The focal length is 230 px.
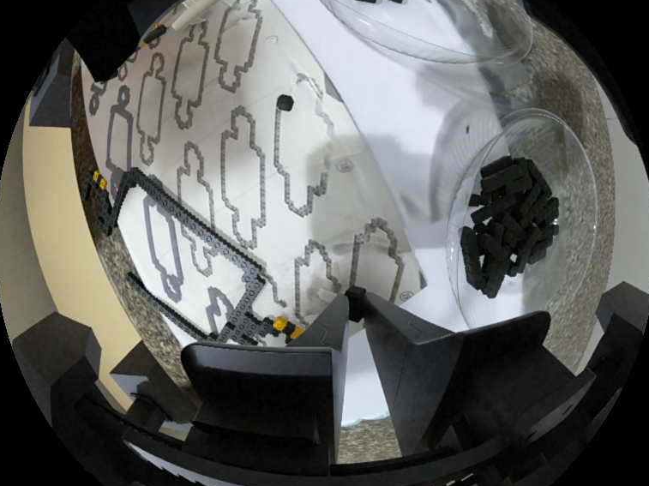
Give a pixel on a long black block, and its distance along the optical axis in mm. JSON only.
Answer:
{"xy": [493, 280], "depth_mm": 137}

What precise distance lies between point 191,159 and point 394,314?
15.1 cm

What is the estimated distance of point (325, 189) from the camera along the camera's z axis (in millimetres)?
134

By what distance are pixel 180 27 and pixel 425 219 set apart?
0.238 metres

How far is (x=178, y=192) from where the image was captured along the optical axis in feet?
0.446

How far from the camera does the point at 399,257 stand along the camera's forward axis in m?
0.145

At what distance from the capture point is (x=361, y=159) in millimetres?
129

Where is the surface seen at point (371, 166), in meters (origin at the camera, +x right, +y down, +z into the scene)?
(0.028, -0.046, 0.130)

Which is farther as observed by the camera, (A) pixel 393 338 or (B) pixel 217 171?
(B) pixel 217 171

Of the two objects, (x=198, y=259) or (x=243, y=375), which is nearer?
(x=243, y=375)

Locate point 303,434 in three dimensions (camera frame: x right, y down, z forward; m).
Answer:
(-0.004, 0.033, 0.029)

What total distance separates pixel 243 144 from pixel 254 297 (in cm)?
10.1

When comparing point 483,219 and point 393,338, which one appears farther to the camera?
point 483,219

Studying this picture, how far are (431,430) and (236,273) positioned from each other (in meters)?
0.144

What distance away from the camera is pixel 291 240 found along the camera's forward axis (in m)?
0.143

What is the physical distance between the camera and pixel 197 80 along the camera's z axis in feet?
0.374

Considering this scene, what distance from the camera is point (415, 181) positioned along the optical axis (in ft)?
0.441

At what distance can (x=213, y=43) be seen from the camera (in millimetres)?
106
